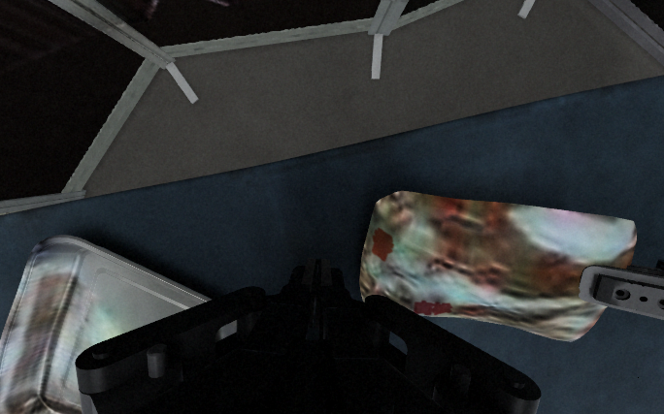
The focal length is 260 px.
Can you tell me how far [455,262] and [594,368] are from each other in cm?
21.5

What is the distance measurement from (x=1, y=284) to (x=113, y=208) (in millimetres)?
115

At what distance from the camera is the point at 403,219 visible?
0.18 m

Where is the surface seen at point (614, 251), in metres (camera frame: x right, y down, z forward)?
(0.162, 0.026, 0.156)

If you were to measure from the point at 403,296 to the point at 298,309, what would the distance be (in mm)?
112

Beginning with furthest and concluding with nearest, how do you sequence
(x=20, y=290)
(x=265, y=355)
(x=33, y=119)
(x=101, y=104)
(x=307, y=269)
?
1. (x=101, y=104)
2. (x=33, y=119)
3. (x=20, y=290)
4. (x=307, y=269)
5. (x=265, y=355)

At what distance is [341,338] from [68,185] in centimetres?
110.8

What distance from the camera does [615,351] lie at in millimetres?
242

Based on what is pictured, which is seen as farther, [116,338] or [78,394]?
[78,394]

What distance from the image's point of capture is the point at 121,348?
0.233 feet

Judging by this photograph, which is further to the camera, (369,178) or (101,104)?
(101,104)

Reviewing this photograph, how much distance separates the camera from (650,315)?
146mm

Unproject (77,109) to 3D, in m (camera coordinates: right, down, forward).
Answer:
(-0.657, -0.250, 0.670)

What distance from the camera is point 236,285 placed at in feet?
0.69

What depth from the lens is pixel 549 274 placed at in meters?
0.16

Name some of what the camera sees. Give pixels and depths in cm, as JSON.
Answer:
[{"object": "snack bag", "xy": [450, 251], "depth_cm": 16.6}]

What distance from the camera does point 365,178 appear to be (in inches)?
7.97

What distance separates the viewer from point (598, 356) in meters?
0.24
